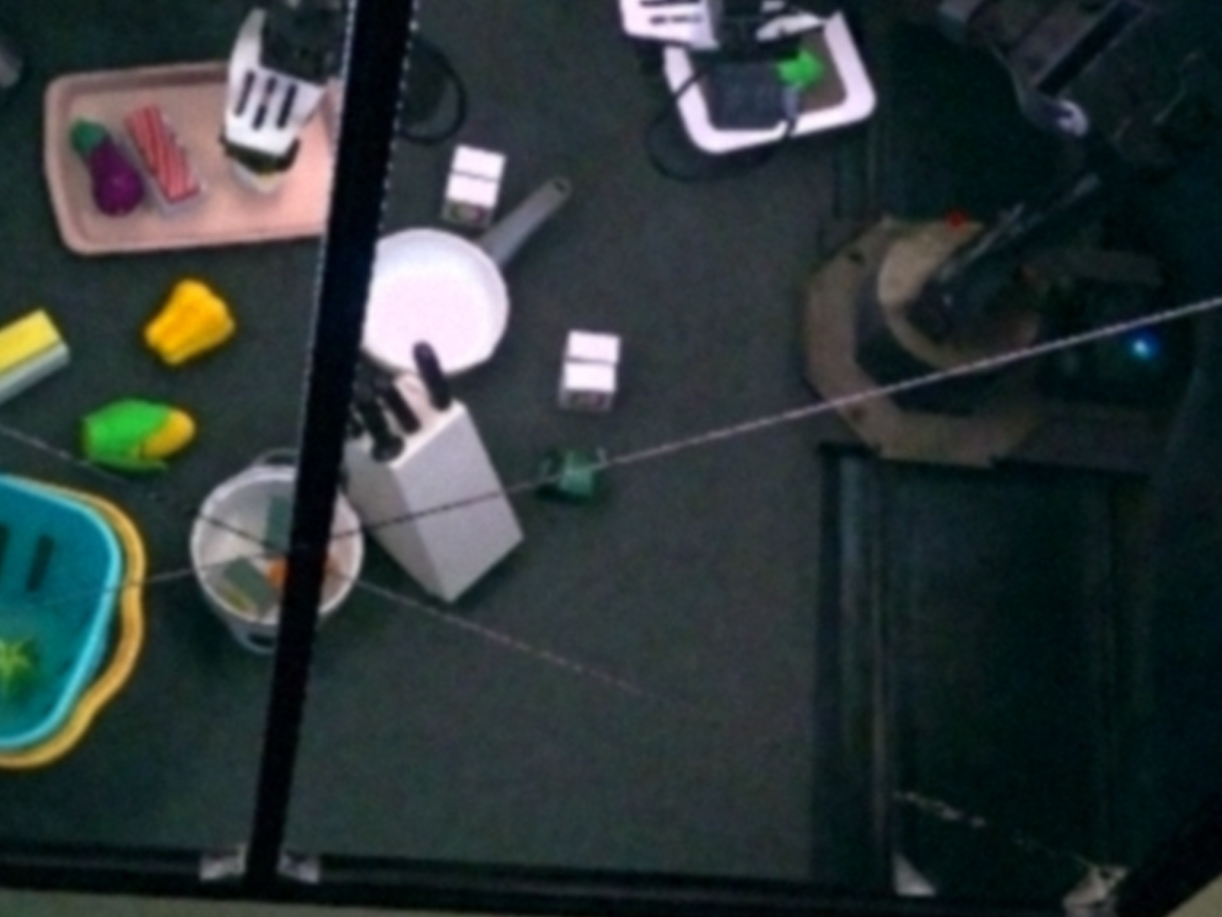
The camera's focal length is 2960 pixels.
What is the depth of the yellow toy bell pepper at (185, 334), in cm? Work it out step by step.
Physical span ≈ 5.8 cm
Edges: (165, 361), (214, 296)
Apparent span = √((214 − 165)² + (361 − 296)²) = 81 px
Distance = focal length × physical span ÷ apparent span = 2960 × 5.8 ÷ 81 = 212.0 cm
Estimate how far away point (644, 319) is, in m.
2.23
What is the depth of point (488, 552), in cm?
210.1
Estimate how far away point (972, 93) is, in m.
2.37
